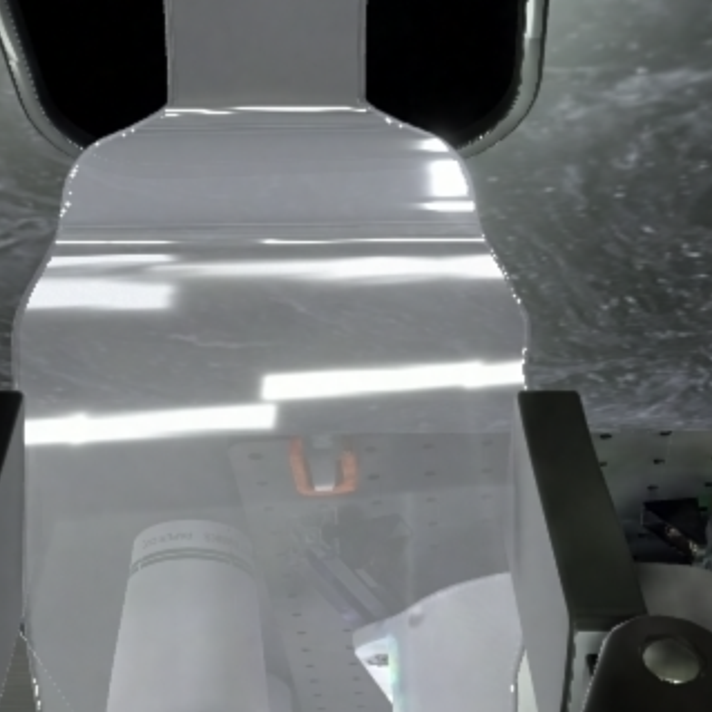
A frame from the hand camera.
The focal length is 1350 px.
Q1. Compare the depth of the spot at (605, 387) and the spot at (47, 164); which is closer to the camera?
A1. the spot at (47, 164)

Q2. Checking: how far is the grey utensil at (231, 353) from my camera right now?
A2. 0.152 m

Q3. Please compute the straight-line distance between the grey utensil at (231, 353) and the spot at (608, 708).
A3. 0.061 m

